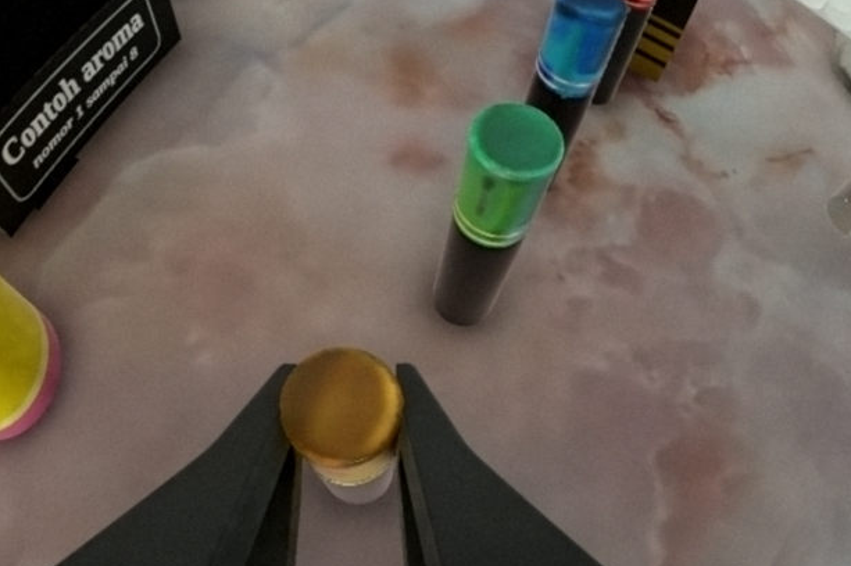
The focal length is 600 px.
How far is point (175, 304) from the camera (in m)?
0.180
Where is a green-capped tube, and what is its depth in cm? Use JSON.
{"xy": [489, 219], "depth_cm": 12.3}
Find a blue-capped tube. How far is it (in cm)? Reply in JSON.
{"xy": [590, 2], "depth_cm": 13.3}
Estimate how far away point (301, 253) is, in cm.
18.9
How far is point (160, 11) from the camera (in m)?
0.214
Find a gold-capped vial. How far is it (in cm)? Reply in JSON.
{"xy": [343, 448], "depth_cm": 8.4}
